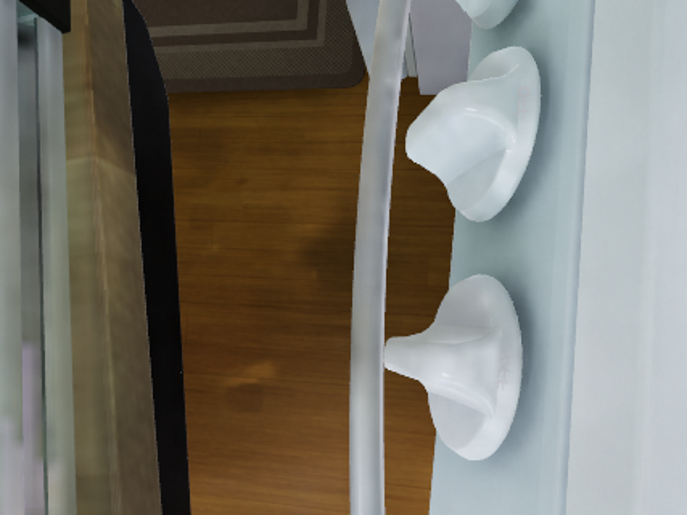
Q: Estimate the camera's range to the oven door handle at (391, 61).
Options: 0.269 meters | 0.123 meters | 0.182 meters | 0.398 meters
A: 0.269 meters
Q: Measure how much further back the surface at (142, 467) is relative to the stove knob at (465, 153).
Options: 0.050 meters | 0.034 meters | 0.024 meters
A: 0.050 meters
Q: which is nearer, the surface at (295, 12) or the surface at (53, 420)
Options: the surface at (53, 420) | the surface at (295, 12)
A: the surface at (53, 420)
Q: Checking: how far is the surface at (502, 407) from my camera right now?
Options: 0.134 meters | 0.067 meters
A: 0.134 meters
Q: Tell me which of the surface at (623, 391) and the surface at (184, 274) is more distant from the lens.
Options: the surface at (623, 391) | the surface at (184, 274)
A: the surface at (184, 274)
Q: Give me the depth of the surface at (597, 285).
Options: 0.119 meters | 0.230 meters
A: 0.119 meters
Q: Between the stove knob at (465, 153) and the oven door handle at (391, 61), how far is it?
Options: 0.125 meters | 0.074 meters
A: 0.125 meters
